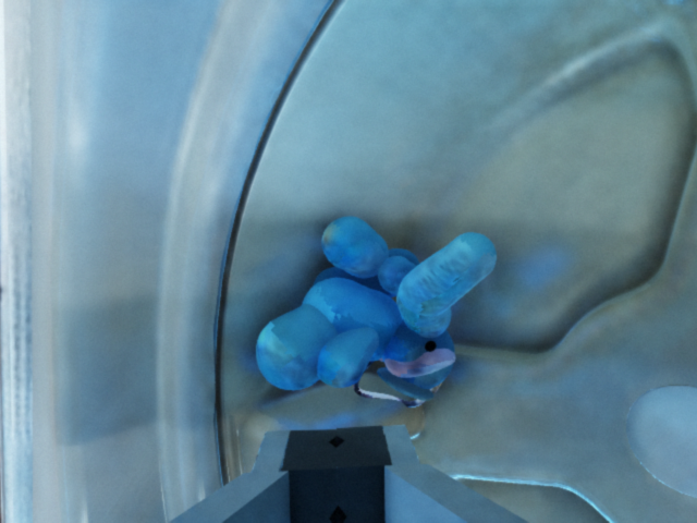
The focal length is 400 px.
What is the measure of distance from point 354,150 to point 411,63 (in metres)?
0.031

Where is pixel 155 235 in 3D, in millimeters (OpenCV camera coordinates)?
(-58, -8, 121)

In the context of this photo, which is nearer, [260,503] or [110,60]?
[260,503]

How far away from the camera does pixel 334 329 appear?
133 mm

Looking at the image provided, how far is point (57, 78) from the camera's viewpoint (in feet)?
0.311

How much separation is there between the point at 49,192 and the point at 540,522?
0.631 feet

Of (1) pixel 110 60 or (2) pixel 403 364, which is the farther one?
(2) pixel 403 364

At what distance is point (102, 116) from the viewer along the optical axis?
9.8 cm

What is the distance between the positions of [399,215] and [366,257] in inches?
1.49

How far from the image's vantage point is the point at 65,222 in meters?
0.107

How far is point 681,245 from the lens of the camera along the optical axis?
103 millimetres

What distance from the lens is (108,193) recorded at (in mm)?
108

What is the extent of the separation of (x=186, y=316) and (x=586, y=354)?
0.121 m

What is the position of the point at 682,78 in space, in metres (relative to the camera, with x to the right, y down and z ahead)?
(0.093, -0.051, 0.111)

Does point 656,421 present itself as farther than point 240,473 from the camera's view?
No

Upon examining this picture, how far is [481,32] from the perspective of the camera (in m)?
0.105

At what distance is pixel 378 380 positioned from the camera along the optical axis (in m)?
0.171
